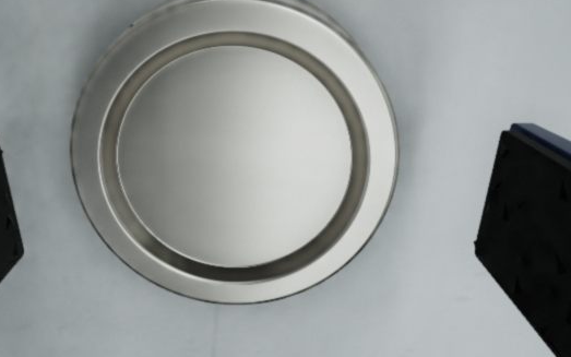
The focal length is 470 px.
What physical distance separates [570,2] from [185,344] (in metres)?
0.133

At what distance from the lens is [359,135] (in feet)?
0.332

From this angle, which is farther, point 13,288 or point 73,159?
point 13,288

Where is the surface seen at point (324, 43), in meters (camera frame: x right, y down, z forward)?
(0.007, -0.025, 0.092)

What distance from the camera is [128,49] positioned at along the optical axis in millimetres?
90

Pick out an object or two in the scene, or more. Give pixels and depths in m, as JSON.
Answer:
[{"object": "silver metal lid", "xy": [244, 187], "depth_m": 0.107}]

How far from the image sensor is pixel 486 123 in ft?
0.400

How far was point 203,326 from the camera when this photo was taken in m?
0.141

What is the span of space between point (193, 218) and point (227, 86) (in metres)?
0.032

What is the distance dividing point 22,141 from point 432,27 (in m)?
0.102

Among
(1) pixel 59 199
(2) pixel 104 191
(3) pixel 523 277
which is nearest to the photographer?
(3) pixel 523 277

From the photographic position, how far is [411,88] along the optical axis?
11.7cm

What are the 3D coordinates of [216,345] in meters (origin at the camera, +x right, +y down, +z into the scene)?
(-0.021, 0.052, 0.144)

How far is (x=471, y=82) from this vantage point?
11.8 cm

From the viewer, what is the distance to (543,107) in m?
0.121

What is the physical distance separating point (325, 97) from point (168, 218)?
4.5cm

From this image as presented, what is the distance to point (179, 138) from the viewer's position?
0.101m
